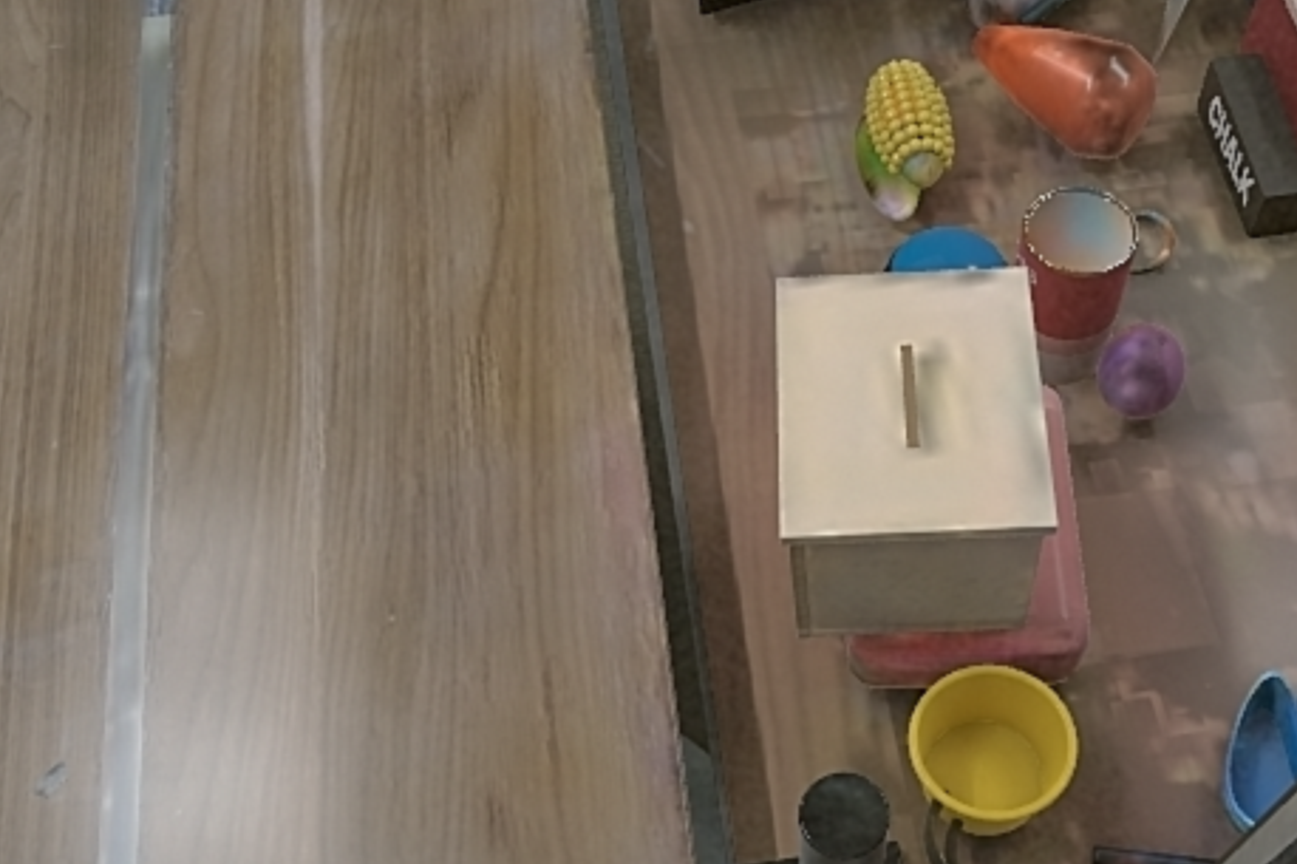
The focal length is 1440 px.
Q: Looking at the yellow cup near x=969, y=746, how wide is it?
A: 3.4 inches
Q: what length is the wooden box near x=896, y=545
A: 7.1 inches
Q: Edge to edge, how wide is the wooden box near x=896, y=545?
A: 4.9 inches
